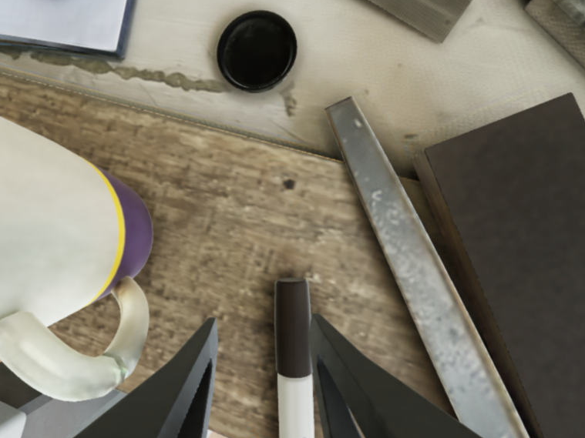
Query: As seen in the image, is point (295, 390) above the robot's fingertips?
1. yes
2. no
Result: 2
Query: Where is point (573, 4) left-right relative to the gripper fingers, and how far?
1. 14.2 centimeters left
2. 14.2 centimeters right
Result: 2
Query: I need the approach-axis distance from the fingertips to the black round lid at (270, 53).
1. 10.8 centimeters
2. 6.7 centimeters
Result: 1
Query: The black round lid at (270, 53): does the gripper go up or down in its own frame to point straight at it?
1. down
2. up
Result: 2
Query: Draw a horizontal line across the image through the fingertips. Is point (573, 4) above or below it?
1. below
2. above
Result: 2
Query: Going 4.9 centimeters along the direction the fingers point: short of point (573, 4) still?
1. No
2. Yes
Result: 2
